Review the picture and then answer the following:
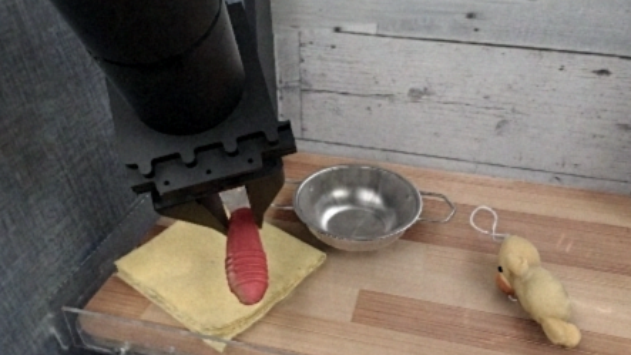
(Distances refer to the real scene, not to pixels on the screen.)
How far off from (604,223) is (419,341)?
20.7 centimetres

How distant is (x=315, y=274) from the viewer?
13.60 inches

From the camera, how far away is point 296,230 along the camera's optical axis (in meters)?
0.388

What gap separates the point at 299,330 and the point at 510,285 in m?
0.142

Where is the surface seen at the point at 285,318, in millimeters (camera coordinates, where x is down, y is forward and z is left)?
(95, 311, 19)

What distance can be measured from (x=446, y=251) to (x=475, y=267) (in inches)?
0.97

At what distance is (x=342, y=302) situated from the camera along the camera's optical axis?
0.322 meters

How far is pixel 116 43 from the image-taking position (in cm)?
17.1

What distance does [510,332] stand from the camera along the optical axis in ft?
0.974

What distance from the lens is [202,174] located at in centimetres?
23.1

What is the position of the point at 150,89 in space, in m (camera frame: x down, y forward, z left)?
(-0.032, 0.196, 0.064)

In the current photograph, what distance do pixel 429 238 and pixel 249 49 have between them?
0.208 meters

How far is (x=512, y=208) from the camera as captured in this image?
408 mm

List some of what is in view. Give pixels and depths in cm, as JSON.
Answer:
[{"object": "silver metal container", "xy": [366, 210], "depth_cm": 40.6}, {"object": "yellow plush duck", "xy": [537, 283], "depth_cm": 29.3}]

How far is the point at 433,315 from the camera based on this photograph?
0.310 m
